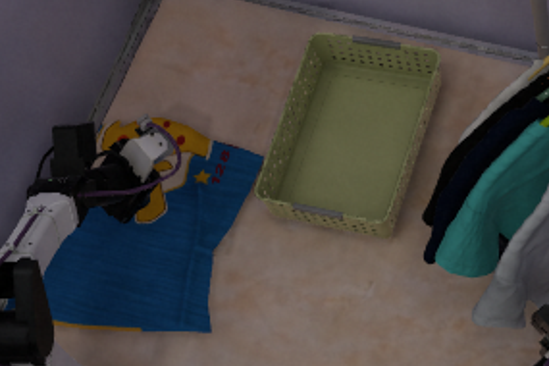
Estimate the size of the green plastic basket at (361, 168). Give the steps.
Actual span ≈ 30.7 cm
Edge pixels: (318, 225), (379, 38)
Apparent span = sqrt((379 - 318)^2 + (225 - 38)^2) = 197 px
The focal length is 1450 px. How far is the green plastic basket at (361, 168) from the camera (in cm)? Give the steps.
Depth = focal length * actual span / apparent span = 1450 * 30.7 / 197 = 226.0 cm
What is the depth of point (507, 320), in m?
1.832
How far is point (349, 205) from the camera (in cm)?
222.3
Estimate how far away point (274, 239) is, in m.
2.240
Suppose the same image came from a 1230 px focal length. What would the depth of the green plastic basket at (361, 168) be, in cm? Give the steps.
Depth = focal length * actual span / apparent span = 1230 * 30.7 / 197 = 191.7 cm
